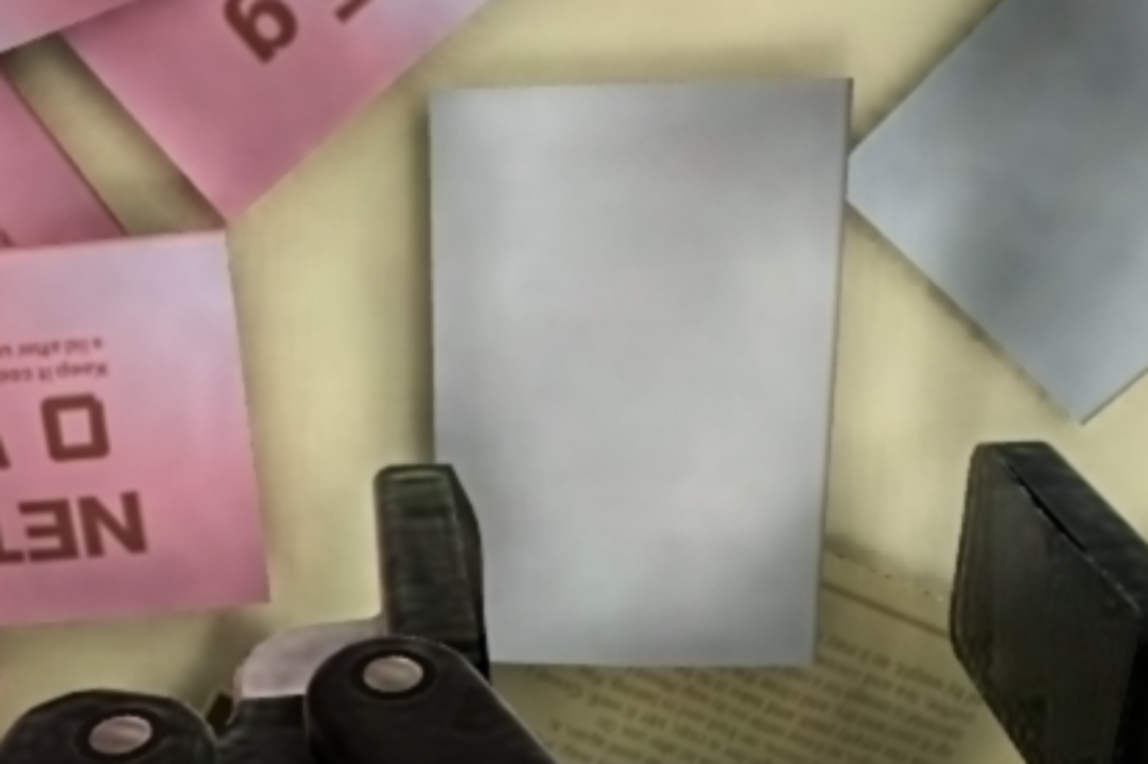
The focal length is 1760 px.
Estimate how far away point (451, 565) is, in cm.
14.1
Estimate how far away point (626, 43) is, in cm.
16.5
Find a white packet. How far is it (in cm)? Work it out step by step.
Position in the image: (601, 465)
Edges: (640, 84), (640, 666)
Span in pixels = 666 − 84 = 582 px
True span ≈ 5.8 cm
Distance from the camera = focal length × true span / span in pixels = 1760 × 5.8 / 582 = 17.5 cm
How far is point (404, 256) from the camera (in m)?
0.17
